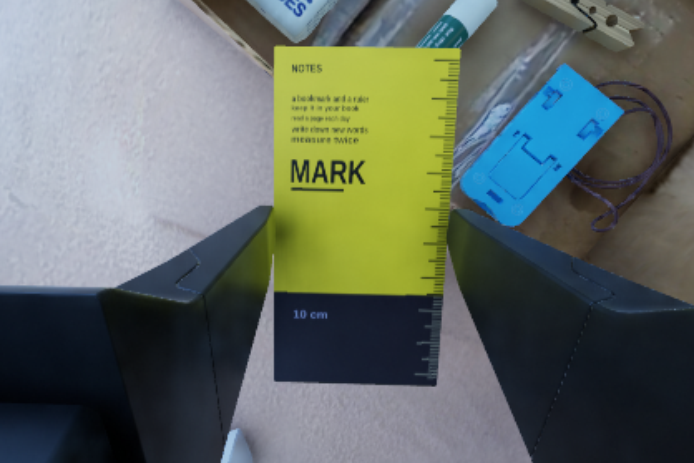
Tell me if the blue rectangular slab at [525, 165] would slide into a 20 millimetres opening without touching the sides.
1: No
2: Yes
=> 1
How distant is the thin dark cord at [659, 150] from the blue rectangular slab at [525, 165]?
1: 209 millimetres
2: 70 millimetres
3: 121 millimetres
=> 2
